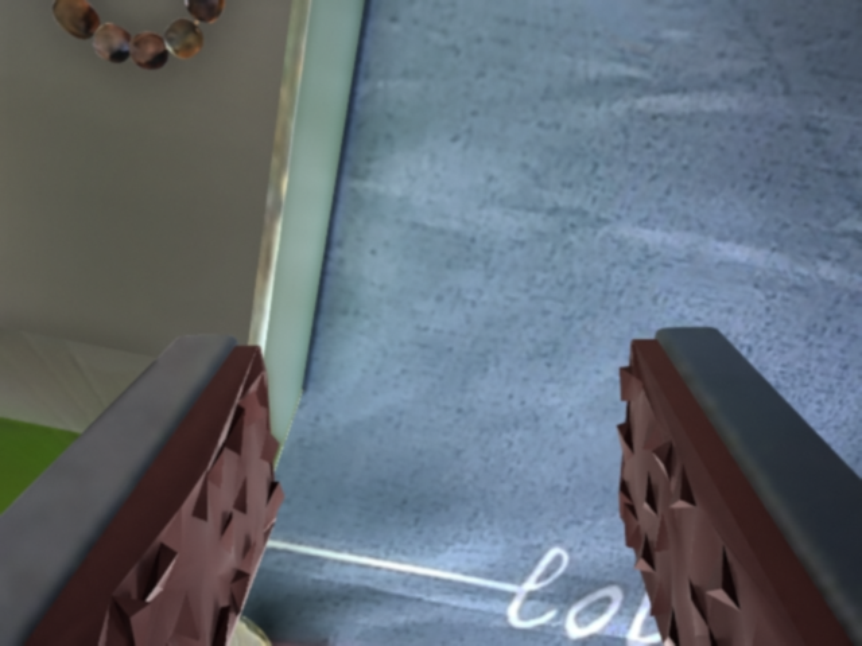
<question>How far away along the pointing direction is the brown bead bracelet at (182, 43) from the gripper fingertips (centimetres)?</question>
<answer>roughly 10.5 centimetres</answer>
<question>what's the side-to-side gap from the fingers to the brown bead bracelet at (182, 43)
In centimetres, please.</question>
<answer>left: 5.3 centimetres</answer>
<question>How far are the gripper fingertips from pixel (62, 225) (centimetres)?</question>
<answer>roughly 14.3 centimetres</answer>
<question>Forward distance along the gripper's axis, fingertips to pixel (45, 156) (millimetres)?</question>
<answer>roughly 114 millimetres</answer>
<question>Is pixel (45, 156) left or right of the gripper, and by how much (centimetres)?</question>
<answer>left: 8.8 centimetres</answer>
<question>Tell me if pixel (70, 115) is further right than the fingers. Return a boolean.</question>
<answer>false</answer>
